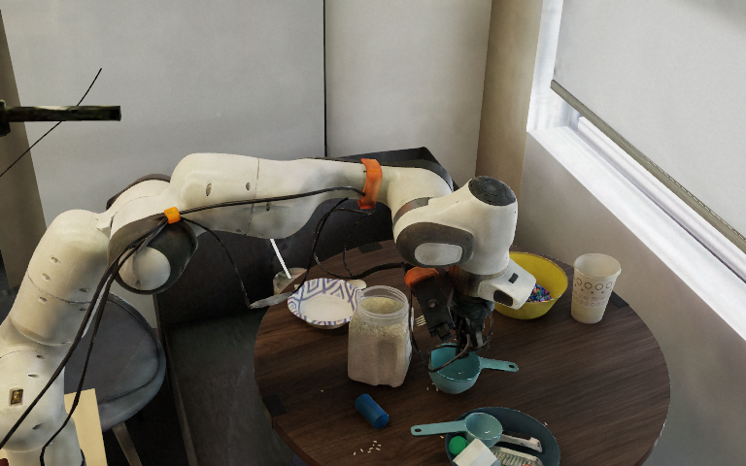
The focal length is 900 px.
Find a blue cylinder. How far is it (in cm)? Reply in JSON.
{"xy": [363, 406], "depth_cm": 151.2}
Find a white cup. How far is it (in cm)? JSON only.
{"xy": [588, 305], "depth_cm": 173.4}
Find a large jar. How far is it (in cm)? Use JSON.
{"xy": [373, 327], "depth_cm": 153.1}
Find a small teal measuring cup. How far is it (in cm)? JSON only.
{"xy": [470, 425], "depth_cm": 145.0}
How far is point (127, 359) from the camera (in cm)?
260.2
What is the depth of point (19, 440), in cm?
127.0
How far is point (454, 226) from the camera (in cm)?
127.6
